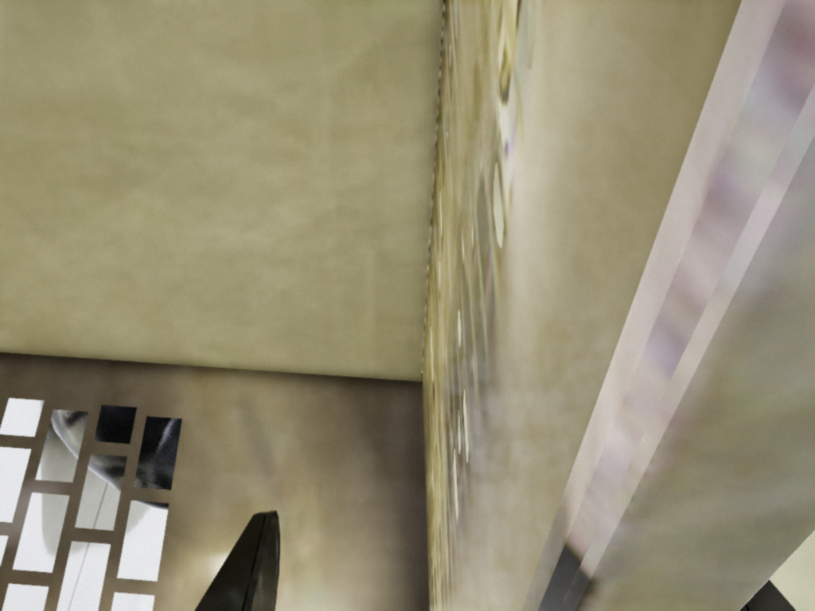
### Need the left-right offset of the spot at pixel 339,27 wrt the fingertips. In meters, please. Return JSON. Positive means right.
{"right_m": -0.022}

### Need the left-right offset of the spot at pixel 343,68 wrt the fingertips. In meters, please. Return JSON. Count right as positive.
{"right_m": -0.021}

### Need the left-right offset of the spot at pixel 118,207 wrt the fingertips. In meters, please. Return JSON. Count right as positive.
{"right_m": -0.085}

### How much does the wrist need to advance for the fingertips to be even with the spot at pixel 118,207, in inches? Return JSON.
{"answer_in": 6.4}

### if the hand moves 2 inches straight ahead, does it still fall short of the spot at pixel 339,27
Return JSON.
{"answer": true}

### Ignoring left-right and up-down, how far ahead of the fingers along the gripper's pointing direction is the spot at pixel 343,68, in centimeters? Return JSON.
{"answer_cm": 13.8}

